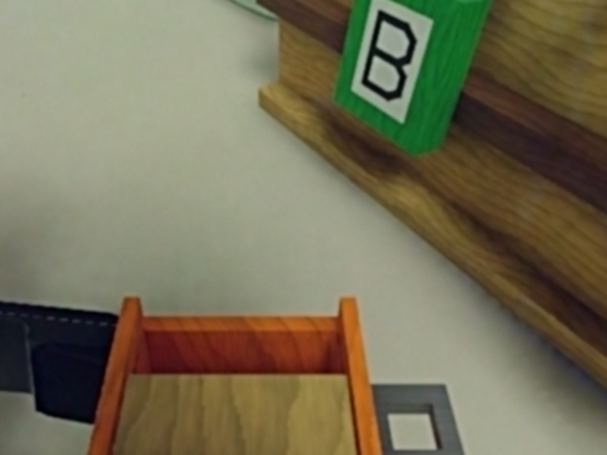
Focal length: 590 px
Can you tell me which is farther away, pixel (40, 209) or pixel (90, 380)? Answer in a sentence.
Out of pixel (40, 209) and pixel (90, 380), the one further from the camera is pixel (40, 209).
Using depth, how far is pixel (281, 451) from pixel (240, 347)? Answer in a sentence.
A straight line from pixel (281, 451) to pixel (240, 347) would be 1.0 inches long.
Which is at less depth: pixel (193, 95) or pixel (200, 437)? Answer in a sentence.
Between pixel (193, 95) and pixel (200, 437), the one that comes first in depth is pixel (200, 437).
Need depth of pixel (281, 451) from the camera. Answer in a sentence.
Measured from the camera, pixel (281, 451) is 3.5 inches away.
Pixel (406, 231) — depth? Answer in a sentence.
Pixel (406, 231) sits 10.3 inches from the camera.
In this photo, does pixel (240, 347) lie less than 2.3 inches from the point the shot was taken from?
nope
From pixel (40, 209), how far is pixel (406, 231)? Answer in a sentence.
The segment joining pixel (40, 209) and pixel (406, 231) has a length of 6.6 inches.
